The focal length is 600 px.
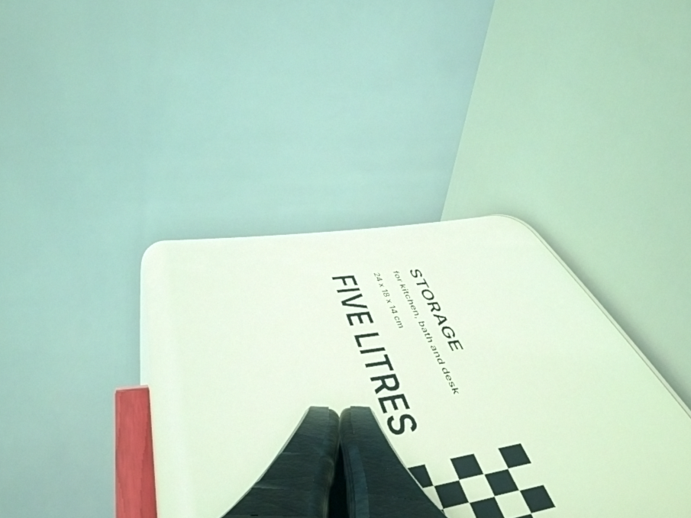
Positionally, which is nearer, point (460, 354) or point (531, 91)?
point (460, 354)

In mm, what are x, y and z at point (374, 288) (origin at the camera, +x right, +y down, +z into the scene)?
(9, 10, 195)

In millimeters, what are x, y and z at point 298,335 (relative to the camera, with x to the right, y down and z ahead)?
(-14, 22, 175)

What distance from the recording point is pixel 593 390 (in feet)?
0.567

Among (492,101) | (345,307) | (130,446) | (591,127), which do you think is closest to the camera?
(130,446)

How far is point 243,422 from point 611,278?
130 millimetres

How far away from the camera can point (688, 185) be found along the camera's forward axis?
0.173m

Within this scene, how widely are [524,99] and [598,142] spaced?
0.153 ft

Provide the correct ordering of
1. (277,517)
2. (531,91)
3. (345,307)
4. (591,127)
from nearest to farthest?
1. (277,517)
2. (345,307)
3. (591,127)
4. (531,91)

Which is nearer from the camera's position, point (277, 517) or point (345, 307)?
point (277, 517)

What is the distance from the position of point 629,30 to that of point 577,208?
2.36 inches

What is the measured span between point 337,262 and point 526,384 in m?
0.071

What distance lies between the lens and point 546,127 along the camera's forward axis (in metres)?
0.230

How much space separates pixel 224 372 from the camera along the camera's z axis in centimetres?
16.2

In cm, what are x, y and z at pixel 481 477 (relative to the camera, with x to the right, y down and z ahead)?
(3.4, 5.4, 14.8)

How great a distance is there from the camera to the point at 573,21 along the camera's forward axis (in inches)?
8.49

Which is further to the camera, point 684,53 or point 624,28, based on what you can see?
point 624,28

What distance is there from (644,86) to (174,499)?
178 mm

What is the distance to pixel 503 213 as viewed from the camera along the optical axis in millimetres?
257

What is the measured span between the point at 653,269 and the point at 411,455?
0.097 meters

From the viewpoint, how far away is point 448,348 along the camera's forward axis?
0.588ft

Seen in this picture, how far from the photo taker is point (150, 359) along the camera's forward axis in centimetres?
16.9

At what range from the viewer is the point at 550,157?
228 millimetres
